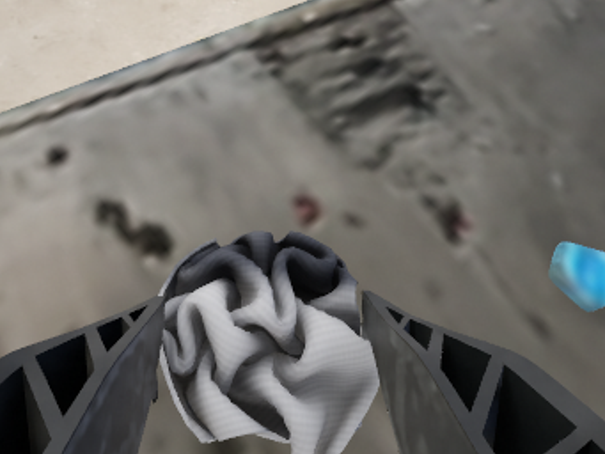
Q: Give me the depth of the surface at (377, 341). I need it in centimeters. Round it. Don't use digits.
A: eleven centimetres
Q: checking depth order, the small blue chip at (582, 282) or the surface at (511, 387) nearer the camera?
A: the surface at (511, 387)
Q: Find the distance between the crumpled grey rag at (247, 369) and the camera. I need it in centimeters. Round it. Don't use digits.
A: eleven centimetres
Q: Range to the surface at (105, 410) (centimeters)? Round it. Don't use digits.
A: eight centimetres
Q: Guess how far the surface at (408, 431) is from the lens. I need it in centimeters. Round it. Don't use digits.
A: nine centimetres
